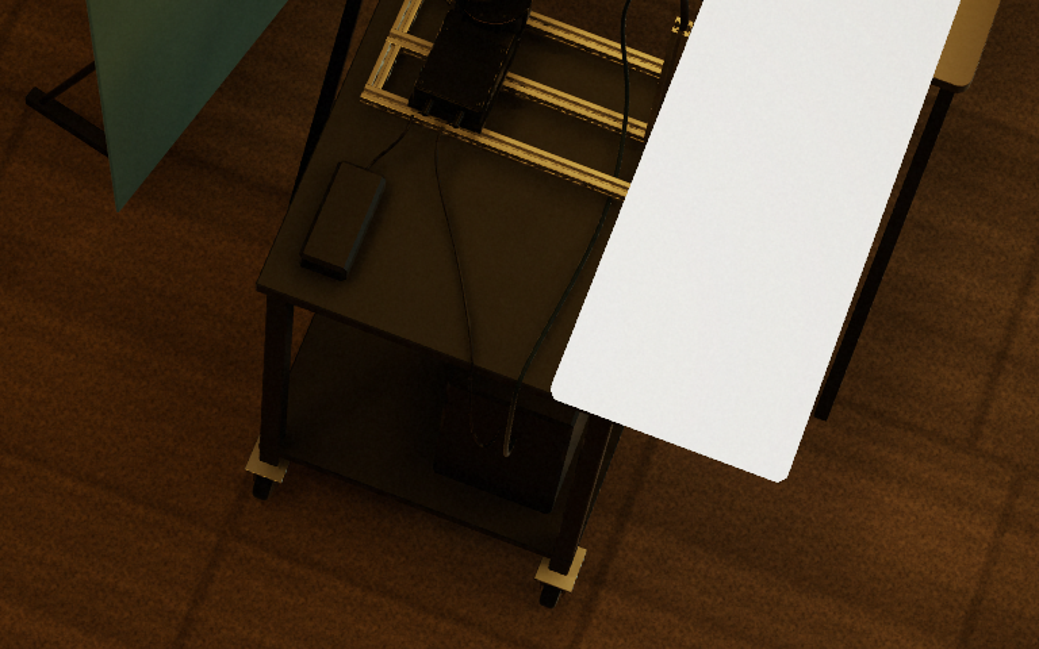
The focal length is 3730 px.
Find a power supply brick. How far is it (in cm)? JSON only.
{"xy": [363, 192], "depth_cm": 450.5}
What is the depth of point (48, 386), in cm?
517.9
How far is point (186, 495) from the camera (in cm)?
513.5
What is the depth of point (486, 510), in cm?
500.5
